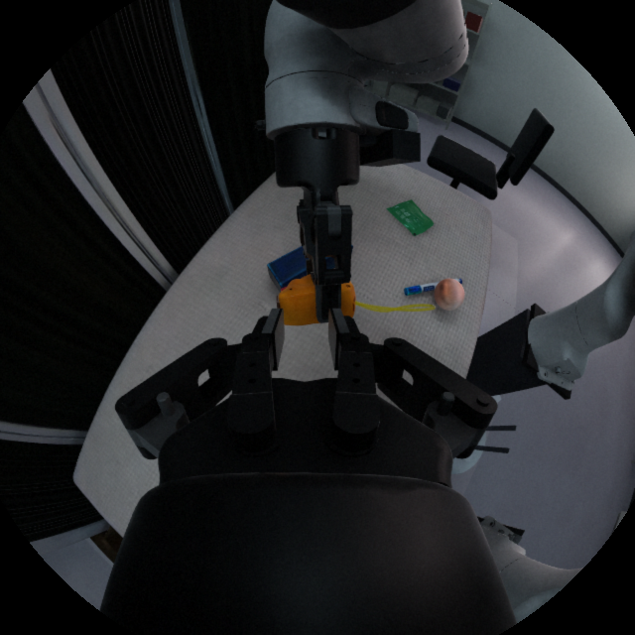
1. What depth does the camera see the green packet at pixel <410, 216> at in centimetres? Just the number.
53.6
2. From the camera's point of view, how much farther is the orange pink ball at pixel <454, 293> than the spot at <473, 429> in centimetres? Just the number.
33.9
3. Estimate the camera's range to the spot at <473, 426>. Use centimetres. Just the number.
6.7
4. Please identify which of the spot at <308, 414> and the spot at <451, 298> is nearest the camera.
spot at <308, 414>
